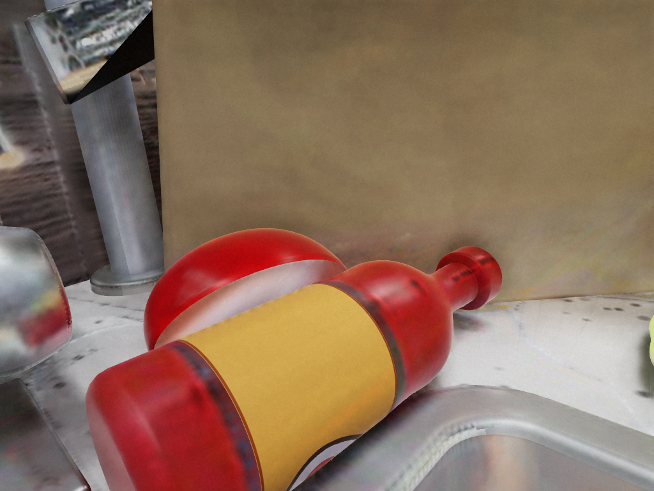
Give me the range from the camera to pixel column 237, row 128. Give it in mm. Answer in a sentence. That's 133 mm.
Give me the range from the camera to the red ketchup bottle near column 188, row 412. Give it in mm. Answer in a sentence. That's 62 mm.
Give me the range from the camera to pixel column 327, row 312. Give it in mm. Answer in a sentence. That's 84 mm.
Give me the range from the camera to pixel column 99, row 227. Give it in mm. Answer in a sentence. That's 217 mm.
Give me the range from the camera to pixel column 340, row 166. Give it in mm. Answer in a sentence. That's 137 mm.
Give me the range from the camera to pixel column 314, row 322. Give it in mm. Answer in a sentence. That's 81 mm.
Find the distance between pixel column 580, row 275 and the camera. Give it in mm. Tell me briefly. 150 mm or so.
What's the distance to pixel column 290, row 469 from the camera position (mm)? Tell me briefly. Looks like 70 mm.
